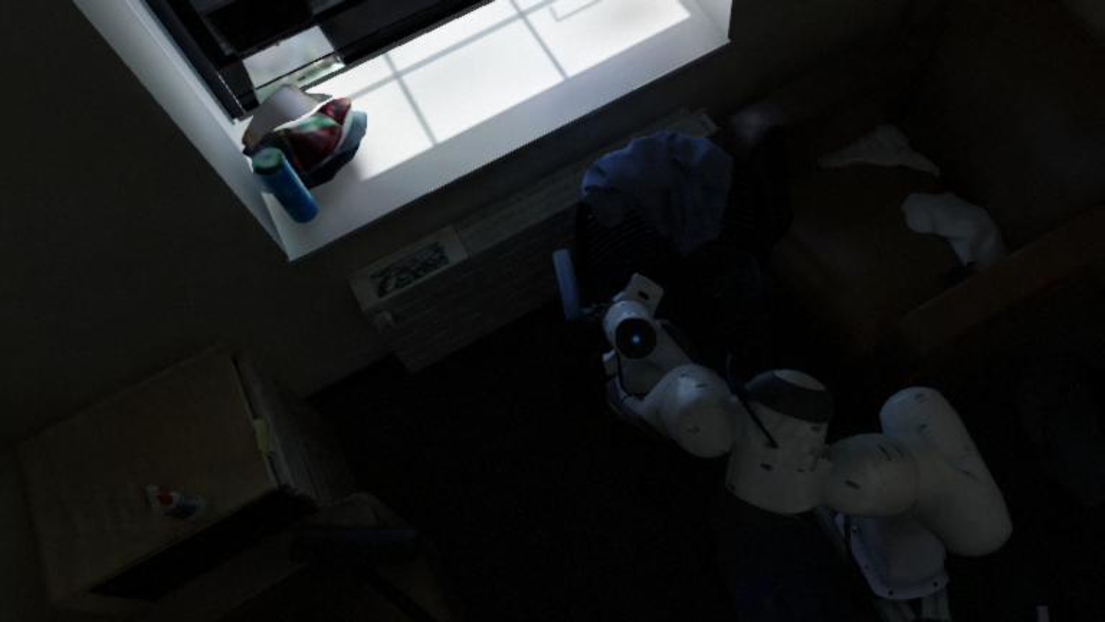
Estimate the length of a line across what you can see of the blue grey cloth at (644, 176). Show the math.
Actual span ≈ 32.0 cm
Opposite edges: (598, 159), (725, 208)
Span in the image = sqrt((725 - 598)^2 + (208 - 159)^2) = 136 px
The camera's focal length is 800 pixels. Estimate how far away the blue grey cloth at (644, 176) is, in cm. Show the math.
Distance from the camera = focal length * actual span / span in the image = 800 * 32.0 / 136 = 188.2 cm
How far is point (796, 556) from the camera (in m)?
1.543
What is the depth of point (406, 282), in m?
2.069
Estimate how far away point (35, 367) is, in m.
1.816
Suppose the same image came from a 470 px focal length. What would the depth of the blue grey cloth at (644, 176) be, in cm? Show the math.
Distance from the camera = focal length * actual span / span in the image = 470 * 32.0 / 136 = 110.6 cm
